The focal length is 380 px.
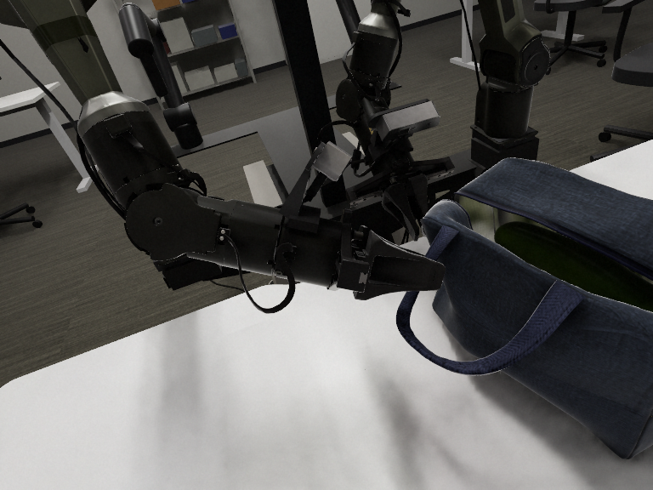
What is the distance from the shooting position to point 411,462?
1.122 feet

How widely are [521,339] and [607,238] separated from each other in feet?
0.33

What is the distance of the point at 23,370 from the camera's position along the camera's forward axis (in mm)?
1625

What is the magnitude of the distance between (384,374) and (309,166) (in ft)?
0.82

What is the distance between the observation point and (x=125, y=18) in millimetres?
893

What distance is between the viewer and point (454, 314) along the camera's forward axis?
0.38 m

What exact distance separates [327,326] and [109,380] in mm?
290

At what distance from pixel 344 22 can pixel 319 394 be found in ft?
3.88

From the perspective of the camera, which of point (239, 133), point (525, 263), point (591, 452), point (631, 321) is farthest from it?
point (239, 133)

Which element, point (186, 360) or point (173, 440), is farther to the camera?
point (186, 360)

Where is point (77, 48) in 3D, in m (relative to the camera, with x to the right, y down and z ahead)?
(-0.190, -0.150, 0.291)

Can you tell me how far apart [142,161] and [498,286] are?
294 millimetres

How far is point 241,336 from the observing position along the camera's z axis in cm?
50.3

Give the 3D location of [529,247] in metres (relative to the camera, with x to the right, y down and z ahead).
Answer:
(0.199, 0.003, 0.374)

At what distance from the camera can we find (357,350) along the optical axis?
1.471 ft

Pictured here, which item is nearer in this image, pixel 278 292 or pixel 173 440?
pixel 173 440

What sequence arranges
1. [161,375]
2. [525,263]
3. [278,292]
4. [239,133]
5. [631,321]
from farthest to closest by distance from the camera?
[239,133], [278,292], [161,375], [525,263], [631,321]

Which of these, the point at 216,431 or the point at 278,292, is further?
the point at 278,292

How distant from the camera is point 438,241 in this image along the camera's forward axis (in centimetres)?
33.0

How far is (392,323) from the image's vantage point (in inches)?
18.43

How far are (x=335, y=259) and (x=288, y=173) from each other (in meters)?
0.63

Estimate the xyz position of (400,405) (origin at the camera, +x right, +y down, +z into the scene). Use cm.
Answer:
(7.4, 16.2, 38.5)

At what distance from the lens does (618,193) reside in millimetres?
288
